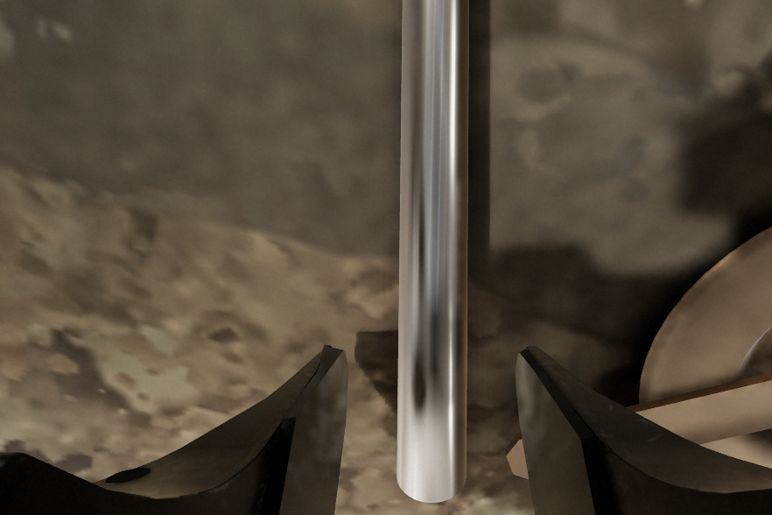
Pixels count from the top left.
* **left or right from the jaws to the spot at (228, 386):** left
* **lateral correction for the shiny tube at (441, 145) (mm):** right: 3
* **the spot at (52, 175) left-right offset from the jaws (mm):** left: 86
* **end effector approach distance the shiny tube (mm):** 15
